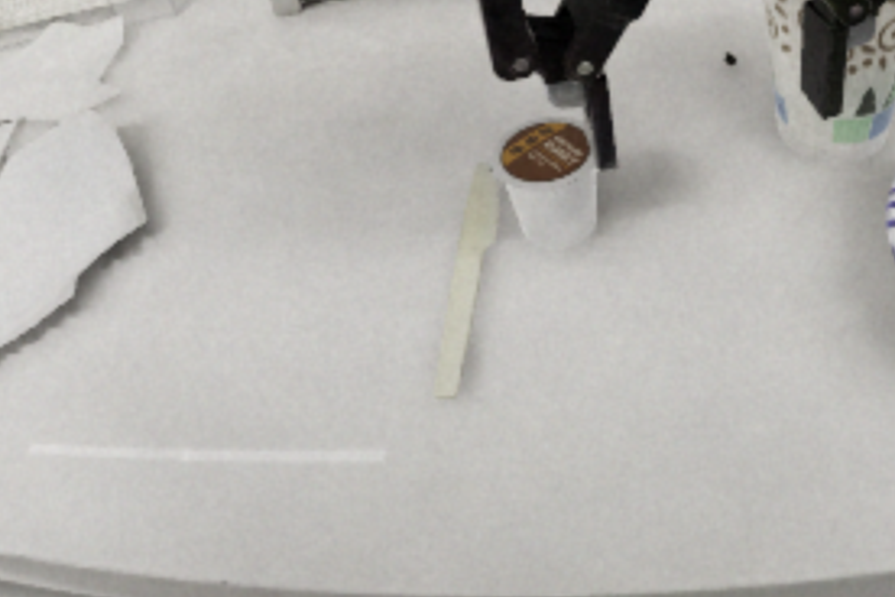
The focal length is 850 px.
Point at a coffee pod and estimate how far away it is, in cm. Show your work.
Pixel: (543, 167)
Edge pixels: (529, 120), (571, 246)
Apparent size = sqrt((571 - 529)^2 + (246 - 120)^2) = 133 px
True size: about 6.2 cm
Distance = focal length * true size / apparent size = 850 * 6.2 / 133 = 39.6 cm
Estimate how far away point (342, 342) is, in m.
0.378
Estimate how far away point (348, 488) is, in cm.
32.4
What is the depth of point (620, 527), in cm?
29.5
